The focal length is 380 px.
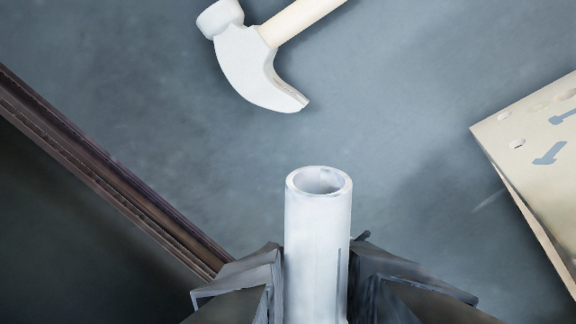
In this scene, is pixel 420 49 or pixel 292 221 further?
pixel 420 49

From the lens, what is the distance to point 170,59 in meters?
0.242

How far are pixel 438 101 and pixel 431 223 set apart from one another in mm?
83

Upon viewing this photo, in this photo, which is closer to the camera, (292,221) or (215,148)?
(292,221)

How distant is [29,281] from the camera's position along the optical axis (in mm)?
209

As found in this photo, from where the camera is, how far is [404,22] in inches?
8.20

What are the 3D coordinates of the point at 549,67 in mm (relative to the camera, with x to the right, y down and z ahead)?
(141, -51, 203)

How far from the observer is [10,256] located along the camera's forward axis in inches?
8.33

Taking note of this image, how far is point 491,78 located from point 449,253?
0.119 metres

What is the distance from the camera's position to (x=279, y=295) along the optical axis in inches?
3.45

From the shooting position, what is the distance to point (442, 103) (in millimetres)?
221

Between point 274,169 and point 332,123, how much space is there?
0.052 meters

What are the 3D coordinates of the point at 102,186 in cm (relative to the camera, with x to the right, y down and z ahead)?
(-13.4, 1.8, 27.0)

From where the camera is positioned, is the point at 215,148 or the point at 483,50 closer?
the point at 483,50

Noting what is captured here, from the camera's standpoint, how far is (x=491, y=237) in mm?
248

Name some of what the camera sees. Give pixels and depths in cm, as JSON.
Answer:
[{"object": "toy hammer", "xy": [247, 52], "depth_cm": 20.4}, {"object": "toy peg", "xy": [319, 292], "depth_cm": 8.2}]

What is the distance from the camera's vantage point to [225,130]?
254mm

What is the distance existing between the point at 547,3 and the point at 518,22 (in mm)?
15
